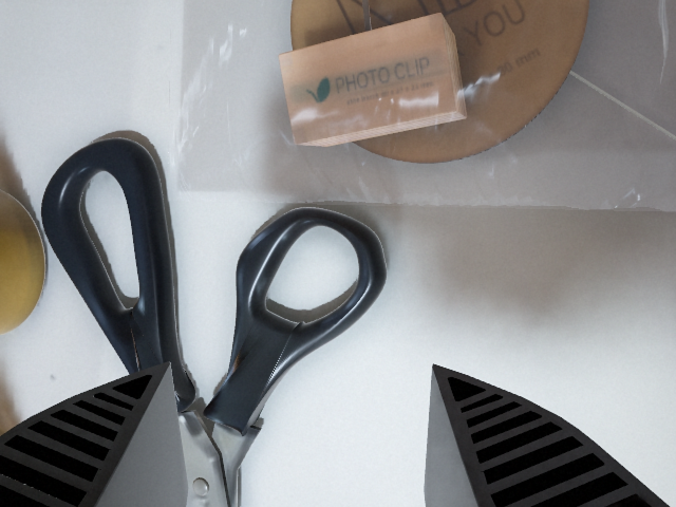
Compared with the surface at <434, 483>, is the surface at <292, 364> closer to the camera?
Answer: no
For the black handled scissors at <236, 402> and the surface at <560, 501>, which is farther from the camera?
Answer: The farther one is the black handled scissors at <236, 402>.
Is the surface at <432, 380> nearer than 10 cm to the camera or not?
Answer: yes
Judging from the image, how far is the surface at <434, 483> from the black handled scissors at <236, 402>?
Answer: About 11.3 cm apart.
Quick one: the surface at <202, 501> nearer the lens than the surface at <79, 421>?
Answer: no
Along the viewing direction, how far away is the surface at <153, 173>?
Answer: I'd say 19.6 cm.
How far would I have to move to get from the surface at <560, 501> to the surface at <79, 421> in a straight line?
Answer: 5.6 cm or so.
